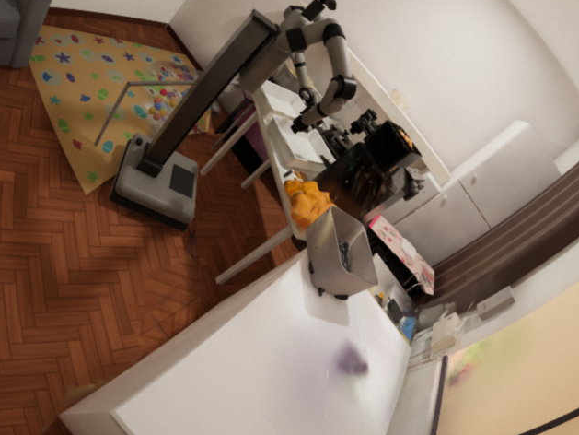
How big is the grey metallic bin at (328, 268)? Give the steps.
Actual size ≈ 33.4 cm
Edge pixels: (326, 209), (348, 295)
Size in the image = √((348 - 326)² + (295 - 209)²) = 89 px
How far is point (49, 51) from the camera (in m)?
1.909
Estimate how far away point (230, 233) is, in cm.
222.1
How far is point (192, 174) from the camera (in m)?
2.010
